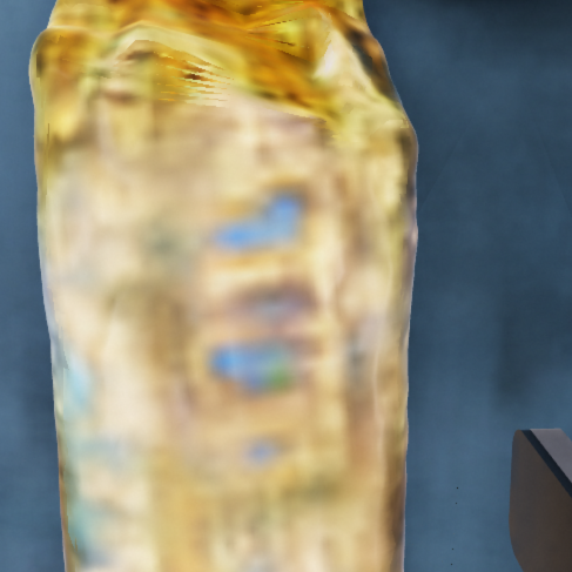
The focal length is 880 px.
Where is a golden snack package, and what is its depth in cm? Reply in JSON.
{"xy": [289, 544], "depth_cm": 12.9}
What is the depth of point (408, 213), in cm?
12.5
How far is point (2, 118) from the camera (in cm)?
16.2
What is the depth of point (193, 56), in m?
0.12
